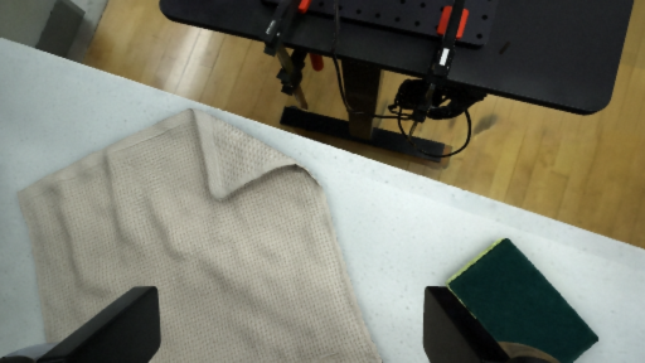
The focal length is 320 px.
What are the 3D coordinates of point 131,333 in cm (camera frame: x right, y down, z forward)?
(-5.2, 4.2, 8.7)

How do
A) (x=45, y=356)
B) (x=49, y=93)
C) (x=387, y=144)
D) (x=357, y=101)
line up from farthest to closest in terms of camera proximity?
(x=387, y=144) > (x=357, y=101) > (x=49, y=93) > (x=45, y=356)

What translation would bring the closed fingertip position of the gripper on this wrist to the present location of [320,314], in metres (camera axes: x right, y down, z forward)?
(0.008, 0.088, 0.195)

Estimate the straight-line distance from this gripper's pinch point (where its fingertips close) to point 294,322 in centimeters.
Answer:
22.1

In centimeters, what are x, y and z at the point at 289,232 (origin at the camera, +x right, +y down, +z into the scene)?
(-3.4, 5.2, 32.3)

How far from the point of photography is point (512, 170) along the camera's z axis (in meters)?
1.117

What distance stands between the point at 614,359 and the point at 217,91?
132.3cm

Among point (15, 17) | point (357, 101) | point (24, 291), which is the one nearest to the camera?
point (24, 291)

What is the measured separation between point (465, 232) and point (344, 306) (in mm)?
138

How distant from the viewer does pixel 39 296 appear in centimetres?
34.9

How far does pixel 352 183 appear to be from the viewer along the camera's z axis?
32.8 cm

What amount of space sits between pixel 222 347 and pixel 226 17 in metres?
0.418

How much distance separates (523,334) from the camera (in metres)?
0.275

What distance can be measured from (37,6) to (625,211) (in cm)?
225.9

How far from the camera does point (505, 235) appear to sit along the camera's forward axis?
0.305 m

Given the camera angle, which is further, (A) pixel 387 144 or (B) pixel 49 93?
(A) pixel 387 144

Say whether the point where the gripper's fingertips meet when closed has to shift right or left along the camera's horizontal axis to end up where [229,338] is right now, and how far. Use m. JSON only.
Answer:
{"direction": "left", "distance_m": 0.083}

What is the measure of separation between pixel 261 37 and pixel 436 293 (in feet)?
1.228

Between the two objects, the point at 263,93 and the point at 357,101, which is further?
the point at 263,93

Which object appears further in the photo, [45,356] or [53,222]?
[53,222]

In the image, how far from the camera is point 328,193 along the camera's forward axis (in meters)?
0.330

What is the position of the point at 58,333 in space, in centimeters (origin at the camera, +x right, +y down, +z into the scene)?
(-28.2, 16.2, 34.0)

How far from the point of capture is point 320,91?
1236mm

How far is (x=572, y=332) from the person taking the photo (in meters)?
0.272

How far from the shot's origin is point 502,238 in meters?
0.297

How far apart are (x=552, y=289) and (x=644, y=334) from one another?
0.094 metres

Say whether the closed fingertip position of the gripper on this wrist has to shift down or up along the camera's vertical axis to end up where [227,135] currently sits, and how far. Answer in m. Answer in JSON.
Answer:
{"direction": "up", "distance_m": 0.090}
